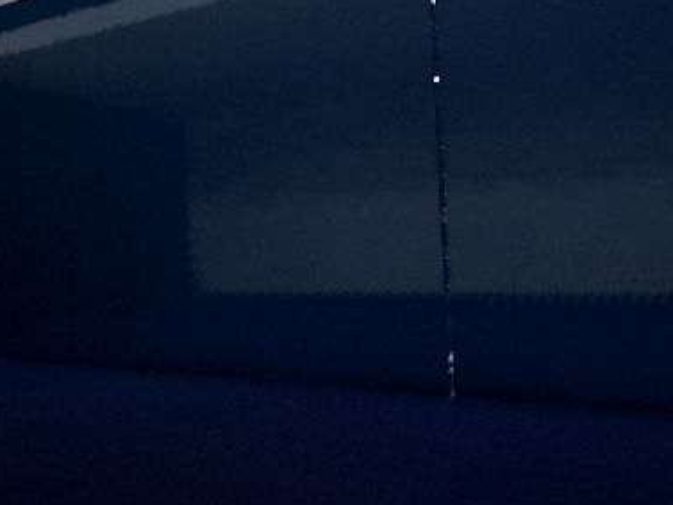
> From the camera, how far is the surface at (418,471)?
The surface at (418,471) sits about 189 mm away.
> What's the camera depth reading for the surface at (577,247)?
The camera is 242 mm from the surface at (577,247).
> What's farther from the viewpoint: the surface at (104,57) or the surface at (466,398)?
The surface at (104,57) is farther.
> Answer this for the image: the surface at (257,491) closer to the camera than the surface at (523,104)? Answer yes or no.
yes
